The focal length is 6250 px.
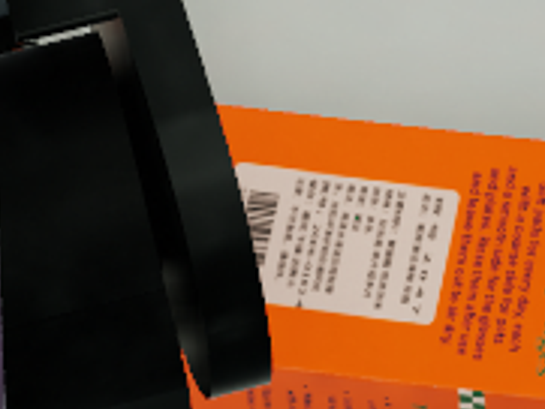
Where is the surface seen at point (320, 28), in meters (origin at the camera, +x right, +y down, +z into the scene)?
(0.012, -0.042, 1.506)

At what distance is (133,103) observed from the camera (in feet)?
3.263

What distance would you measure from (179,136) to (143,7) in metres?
0.024

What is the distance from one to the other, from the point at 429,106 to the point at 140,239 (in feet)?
1.723

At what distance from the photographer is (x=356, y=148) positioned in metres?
1.428

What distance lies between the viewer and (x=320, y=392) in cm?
140.1

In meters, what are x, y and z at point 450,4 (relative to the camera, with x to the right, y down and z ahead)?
(0.043, -0.048, 1.507)

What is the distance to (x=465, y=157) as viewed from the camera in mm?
1424

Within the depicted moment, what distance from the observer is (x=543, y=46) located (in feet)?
4.914

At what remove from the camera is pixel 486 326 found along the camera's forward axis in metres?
1.397

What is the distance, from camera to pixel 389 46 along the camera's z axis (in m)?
1.501

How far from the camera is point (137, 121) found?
0.997 m

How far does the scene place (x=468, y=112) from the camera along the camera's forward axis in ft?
4.882

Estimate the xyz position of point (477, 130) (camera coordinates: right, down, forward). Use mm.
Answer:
(49, -18, 1485)
